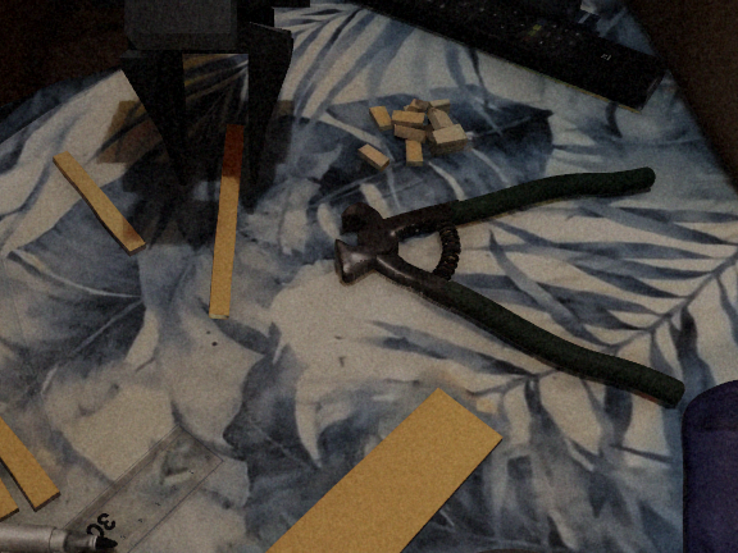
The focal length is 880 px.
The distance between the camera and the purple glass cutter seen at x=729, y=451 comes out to 399 millimeters.
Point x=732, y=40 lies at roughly 512 millimeters from the camera.
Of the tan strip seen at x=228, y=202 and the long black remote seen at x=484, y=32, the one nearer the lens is the tan strip.
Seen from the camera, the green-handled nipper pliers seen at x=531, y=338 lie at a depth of 442 millimeters.
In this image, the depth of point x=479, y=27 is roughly 607 millimeters.
